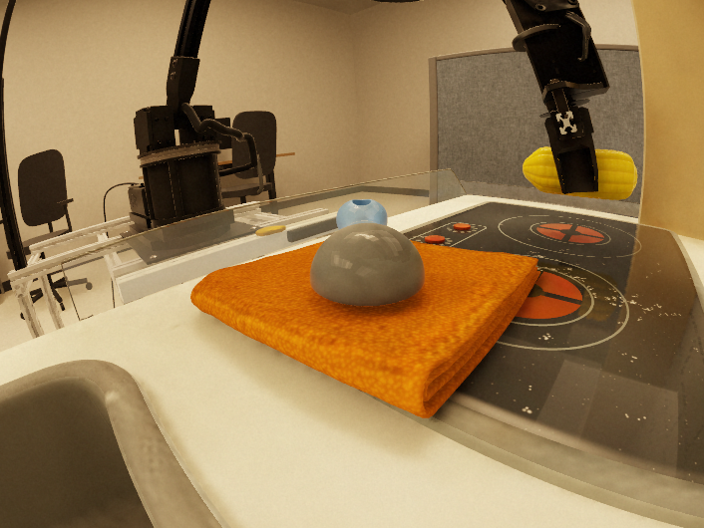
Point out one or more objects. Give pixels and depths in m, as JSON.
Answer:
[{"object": "orange folded cloth", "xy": [414, 362], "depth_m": 0.071}]

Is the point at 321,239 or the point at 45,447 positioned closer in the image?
the point at 45,447

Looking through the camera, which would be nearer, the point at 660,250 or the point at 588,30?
the point at 588,30

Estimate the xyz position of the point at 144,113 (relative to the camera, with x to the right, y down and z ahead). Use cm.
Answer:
(-20.8, -15.0, 26.9)

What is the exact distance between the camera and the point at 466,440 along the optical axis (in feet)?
0.210

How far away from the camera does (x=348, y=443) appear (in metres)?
0.069

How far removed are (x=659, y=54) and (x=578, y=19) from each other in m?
0.125

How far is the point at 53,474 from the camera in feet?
0.241

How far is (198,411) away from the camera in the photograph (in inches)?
3.10

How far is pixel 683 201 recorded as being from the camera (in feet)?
0.600

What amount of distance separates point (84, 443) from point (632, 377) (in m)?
0.181

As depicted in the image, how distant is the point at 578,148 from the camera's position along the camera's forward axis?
0.529ft

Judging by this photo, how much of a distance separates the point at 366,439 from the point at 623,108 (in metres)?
0.505

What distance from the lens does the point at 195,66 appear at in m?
0.291

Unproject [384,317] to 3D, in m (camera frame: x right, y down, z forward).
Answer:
(0.009, 0.014, 0.090)

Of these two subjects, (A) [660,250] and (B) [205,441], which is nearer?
(B) [205,441]

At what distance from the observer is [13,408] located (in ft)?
0.216
